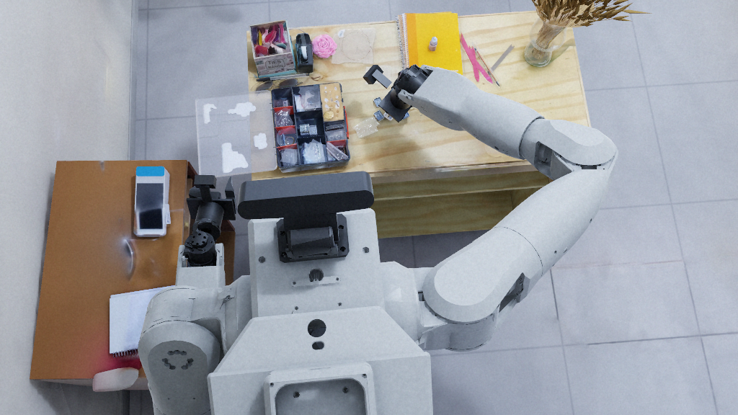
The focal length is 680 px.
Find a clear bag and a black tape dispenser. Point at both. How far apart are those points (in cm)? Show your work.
Clear bag: at (362, 52), depth ~ 184.5 cm
Black tape dispenser: at (305, 64), depth ~ 180.1 cm
Offset across the image ~ 15.4 cm
Depth offset = 184.5 - 180.1 = 4.4 cm
Total distance = sqrt(offset across the image**2 + depth offset**2) = sqrt(15.4**2 + 4.4**2) = 16.0 cm
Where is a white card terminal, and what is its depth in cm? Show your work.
Pixel: (148, 192)
Opposite edges: (151, 236), (153, 166)
Span in the image = sqrt((153 - 151)**2 + (236 - 166)**2) = 70 px
Real span ~ 18.9 cm
Depth = focal length * real span / span in the image = 680 * 18.9 / 70 = 183.6 cm
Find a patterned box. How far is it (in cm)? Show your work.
Pixel: (274, 65)
Opposite edges: (268, 22), (276, 74)
Span in the image = sqrt((276 - 268)**2 + (74 - 22)**2) = 53 px
Real span ~ 13.7 cm
Depth = focal length * real span / span in the image = 680 * 13.7 / 53 = 175.8 cm
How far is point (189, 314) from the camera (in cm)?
100.8
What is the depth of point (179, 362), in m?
1.012
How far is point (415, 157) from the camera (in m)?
1.764
